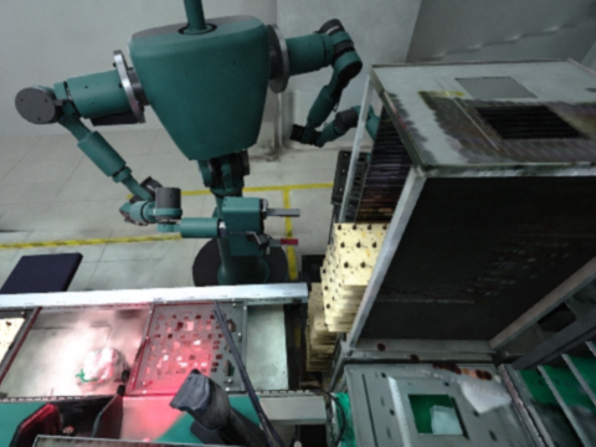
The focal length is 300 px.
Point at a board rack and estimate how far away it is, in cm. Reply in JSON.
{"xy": [538, 217], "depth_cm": 42.8}
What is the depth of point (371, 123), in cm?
83.5
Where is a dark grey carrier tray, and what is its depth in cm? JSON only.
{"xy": [200, 307], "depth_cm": 82.5}
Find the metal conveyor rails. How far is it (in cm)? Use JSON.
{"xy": [281, 289], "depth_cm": 84.9}
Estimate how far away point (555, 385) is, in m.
0.58
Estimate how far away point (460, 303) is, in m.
0.61
